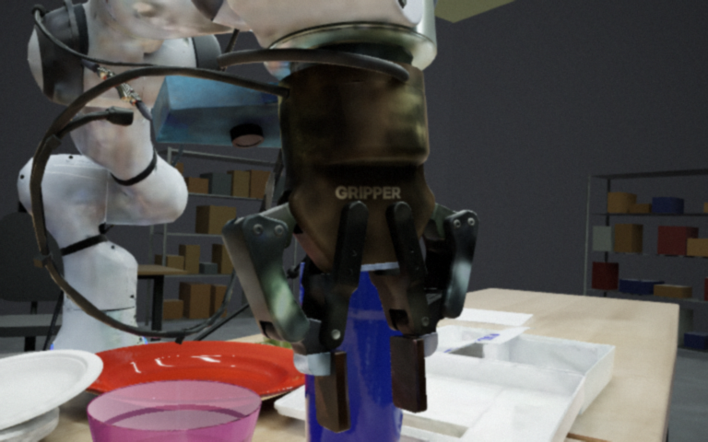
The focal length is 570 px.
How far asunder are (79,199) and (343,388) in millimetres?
762

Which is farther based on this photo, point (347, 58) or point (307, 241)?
point (307, 241)

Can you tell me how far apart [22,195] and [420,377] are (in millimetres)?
813

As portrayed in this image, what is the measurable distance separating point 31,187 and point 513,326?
3.384 feet

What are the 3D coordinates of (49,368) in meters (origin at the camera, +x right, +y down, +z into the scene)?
(-0.272, 0.132, 0.512)

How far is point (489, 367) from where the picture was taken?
61.4cm

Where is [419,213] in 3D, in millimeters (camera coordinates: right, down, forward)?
(34, -4, 293)

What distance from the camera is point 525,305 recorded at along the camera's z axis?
156.8cm

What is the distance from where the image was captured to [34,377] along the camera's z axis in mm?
505

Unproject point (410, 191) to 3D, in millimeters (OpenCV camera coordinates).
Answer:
(29, -15, 292)

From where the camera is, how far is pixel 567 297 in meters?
1.838

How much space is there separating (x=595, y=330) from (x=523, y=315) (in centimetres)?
19.3

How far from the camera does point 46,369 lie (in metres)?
0.512

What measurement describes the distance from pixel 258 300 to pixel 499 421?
0.353 meters

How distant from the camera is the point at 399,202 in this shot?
28.0 centimetres

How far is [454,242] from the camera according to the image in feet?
0.992

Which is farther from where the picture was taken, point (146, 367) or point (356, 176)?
point (146, 367)

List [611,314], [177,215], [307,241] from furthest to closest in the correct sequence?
1. [611,314]
2. [177,215]
3. [307,241]

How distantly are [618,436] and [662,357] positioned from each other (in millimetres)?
456

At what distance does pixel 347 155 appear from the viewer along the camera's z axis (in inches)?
10.03

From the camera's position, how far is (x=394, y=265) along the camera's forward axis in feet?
0.927

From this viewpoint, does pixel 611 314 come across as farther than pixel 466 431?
Yes

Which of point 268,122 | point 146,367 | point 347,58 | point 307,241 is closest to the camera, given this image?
point 347,58
